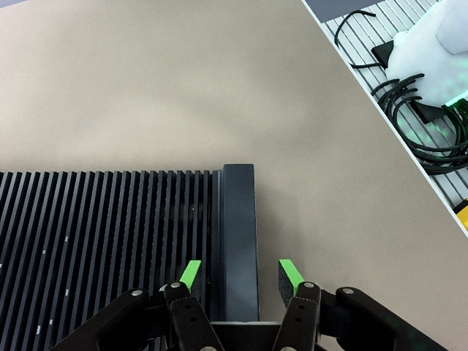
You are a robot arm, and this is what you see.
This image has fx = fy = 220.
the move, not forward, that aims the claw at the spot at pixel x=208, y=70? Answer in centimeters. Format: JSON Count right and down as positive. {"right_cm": -3.4, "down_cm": -19.8}
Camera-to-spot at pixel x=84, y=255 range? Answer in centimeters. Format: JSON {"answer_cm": 17.8}
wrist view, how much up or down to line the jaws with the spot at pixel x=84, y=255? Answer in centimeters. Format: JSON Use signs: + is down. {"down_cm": -0.9}
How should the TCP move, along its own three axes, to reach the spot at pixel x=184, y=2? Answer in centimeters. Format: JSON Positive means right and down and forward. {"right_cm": -6.9, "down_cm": -30.0, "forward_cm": 11.4}
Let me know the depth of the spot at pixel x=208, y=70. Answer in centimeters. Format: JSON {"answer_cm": 25.8}
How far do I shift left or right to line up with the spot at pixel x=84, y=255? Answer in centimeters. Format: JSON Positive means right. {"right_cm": -12.6}
